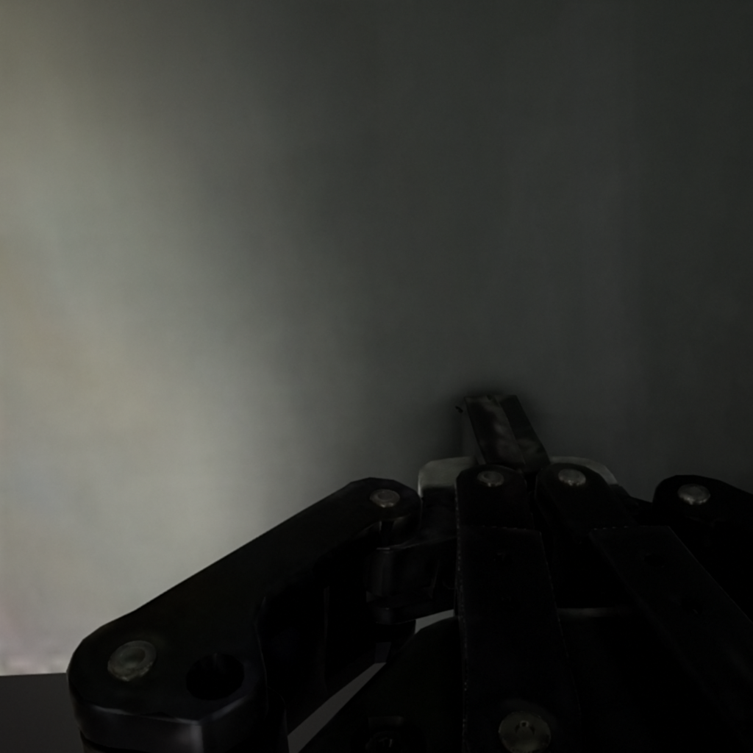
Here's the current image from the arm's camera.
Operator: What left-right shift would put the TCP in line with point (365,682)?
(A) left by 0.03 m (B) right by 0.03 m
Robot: A
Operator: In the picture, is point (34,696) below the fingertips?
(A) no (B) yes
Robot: B
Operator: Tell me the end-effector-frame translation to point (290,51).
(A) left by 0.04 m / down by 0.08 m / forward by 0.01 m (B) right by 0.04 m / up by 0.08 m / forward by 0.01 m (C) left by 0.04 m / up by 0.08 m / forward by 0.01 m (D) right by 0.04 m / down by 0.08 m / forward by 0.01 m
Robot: C
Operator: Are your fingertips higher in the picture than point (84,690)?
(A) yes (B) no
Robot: A
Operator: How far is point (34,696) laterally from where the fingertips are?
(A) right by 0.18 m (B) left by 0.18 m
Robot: B
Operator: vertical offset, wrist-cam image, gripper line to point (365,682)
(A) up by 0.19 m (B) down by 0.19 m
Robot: B
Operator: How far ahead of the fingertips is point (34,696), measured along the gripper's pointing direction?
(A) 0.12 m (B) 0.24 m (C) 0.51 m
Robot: A
